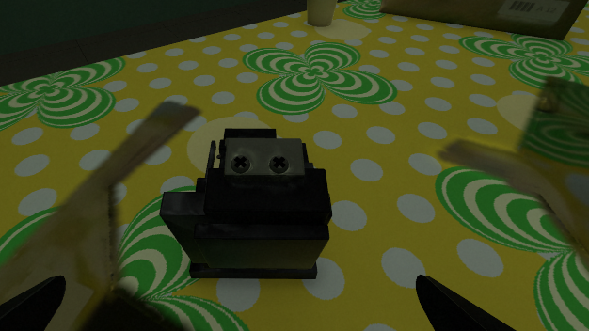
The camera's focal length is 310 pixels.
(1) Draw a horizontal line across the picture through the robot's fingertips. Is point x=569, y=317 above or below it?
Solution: below
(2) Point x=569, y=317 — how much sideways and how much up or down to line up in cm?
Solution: right 17.6 / down 8.3
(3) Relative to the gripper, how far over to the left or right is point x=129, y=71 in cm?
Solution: left 15.4
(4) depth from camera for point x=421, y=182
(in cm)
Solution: 24.9
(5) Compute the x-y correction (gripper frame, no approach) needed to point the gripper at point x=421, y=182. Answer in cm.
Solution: right 13.5 / down 3.9
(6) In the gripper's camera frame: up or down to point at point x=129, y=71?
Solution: up
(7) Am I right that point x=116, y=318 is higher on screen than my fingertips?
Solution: no
